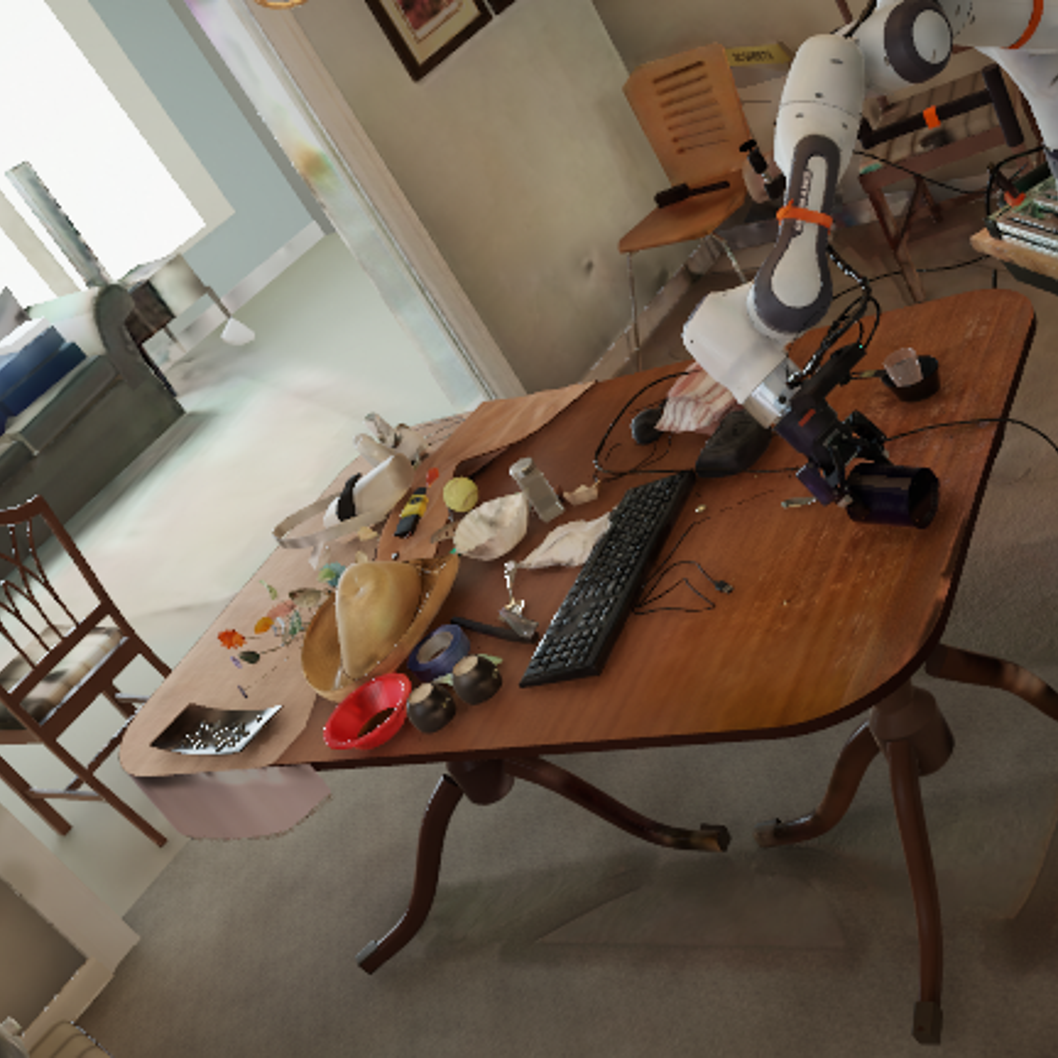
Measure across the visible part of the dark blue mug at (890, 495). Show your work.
Actual span ≈ 10.9 cm
Edges: (855, 492), (937, 499)
Span in pixels = √((937 - 855)² + (499 - 492)²) = 82 px
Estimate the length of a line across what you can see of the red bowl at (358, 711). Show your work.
Actual span ≈ 14.3 cm
Edges: (335, 749), (406, 678)
Span in pixels = √((406 - 335)² + (749 - 678)²) = 100 px
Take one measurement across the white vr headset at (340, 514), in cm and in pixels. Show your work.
Actual span ≈ 26.2 cm
Edges: (296, 548), (410, 462)
Span in pixels = √((410 - 296)² + (548 - 462)²) = 143 px
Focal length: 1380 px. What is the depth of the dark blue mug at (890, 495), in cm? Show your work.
Distance = focal length × actual span / span in pixels = 1380 × 10.9 / 82 = 183.4 cm
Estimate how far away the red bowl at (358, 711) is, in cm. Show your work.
Distance = focal length × actual span / span in pixels = 1380 × 14.3 / 100 = 197.3 cm
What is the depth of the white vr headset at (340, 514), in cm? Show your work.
Distance = focal length × actual span / span in pixels = 1380 × 26.2 / 143 = 252.8 cm
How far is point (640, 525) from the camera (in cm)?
213.9
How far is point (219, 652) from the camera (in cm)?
251.3
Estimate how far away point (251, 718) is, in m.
2.24
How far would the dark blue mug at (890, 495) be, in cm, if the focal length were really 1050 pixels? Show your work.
Distance = focal length × actual span / span in pixels = 1050 × 10.9 / 82 = 139.6 cm
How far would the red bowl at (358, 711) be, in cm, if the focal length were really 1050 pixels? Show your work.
Distance = focal length × actual span / span in pixels = 1050 × 14.3 / 100 = 150.2 cm
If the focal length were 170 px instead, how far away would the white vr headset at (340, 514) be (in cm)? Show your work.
Distance = focal length × actual span / span in pixels = 170 × 26.2 / 143 = 31.1 cm
